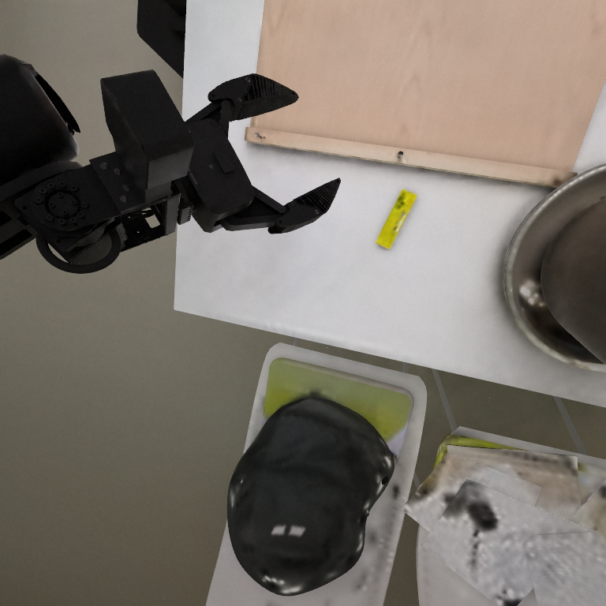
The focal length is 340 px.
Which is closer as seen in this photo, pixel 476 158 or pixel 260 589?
pixel 476 158

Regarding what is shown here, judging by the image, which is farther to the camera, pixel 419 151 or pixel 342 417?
pixel 342 417

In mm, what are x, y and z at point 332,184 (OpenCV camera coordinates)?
(31, -125, 355)

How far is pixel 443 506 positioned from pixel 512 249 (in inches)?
28.49

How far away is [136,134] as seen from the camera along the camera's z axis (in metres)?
0.172

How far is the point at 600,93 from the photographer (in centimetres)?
42.1

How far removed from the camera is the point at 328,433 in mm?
828

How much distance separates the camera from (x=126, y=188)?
23.1 cm

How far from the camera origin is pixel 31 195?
0.219m

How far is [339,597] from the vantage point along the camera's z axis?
2.605ft

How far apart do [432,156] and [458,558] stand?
0.949 metres

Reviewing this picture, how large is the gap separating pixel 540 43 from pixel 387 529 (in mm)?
1031

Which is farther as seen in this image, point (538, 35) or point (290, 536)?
point (290, 536)

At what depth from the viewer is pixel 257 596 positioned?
79.0 centimetres

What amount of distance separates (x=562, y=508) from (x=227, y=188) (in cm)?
106.0

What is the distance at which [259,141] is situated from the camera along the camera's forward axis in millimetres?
516

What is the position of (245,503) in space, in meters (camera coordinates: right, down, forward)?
(-0.138, 0.479, 0.803)

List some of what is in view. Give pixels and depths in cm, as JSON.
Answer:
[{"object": "yellow rectangular block", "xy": [387, 239], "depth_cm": 51.5}, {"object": "glossy black blob", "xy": [330, 450], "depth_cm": 81.8}]
